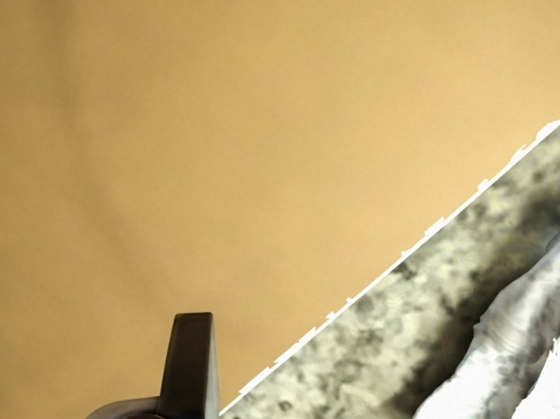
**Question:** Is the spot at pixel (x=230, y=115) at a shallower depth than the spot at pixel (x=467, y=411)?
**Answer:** yes

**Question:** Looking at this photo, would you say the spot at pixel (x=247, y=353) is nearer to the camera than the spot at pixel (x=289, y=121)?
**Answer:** no

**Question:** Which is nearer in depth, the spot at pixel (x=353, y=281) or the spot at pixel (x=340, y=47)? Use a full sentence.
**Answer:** Looking at the spot at pixel (x=353, y=281) and the spot at pixel (x=340, y=47), the camera sits closer to the spot at pixel (x=340, y=47).

